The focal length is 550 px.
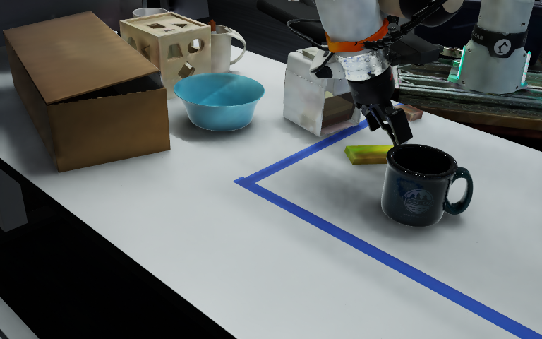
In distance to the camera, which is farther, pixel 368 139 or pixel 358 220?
pixel 368 139

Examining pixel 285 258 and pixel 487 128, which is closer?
pixel 285 258

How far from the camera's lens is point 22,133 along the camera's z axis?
3.395 ft

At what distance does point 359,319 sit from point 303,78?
544 mm

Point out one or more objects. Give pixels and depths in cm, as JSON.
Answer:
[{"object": "cardboard box", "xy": [72, 89], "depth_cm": 89.3}, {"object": "dark mug", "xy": [413, 191], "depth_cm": 80.5}, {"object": "blue bowl", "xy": [203, 98], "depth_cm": 117.2}, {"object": "yellow block", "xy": [375, 150], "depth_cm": 102.1}]

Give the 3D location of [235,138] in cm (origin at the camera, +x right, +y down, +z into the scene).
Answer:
(-6.8, -6.0, 106.6)

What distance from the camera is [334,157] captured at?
1017 millimetres

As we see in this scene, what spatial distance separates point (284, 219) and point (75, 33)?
614 millimetres

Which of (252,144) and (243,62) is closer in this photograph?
(252,144)

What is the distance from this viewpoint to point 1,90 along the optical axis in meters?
1.205

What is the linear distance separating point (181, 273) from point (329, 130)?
1.643 ft

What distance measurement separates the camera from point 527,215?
0.881 metres

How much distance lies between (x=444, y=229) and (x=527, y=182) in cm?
24.2

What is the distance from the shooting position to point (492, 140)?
3.666 feet

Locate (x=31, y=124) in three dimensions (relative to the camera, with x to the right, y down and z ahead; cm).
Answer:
(-46.2, -8.6, 107.0)

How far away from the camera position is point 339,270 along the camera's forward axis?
740 mm

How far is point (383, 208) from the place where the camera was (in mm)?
861

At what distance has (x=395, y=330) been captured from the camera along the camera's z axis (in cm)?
65.2
